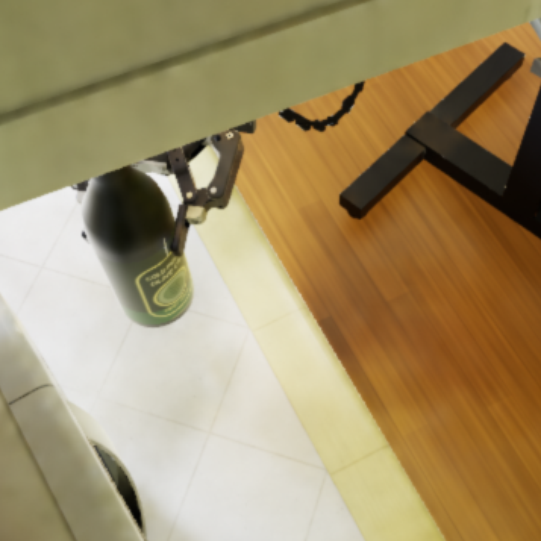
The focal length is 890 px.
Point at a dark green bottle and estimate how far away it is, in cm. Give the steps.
Location: (134, 258)
Opposite edges: (98, 262), (173, 235)
Size in pixels = √((173 - 98)² + (262 - 235)²) = 80 px
Actual size ≈ 6.1 cm
Distance = focal length · actual size / size in pixels = 890 · 6.1 / 80 = 67.9 cm
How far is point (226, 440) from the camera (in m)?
0.79
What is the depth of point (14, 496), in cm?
49.9
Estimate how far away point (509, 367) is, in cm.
175.9
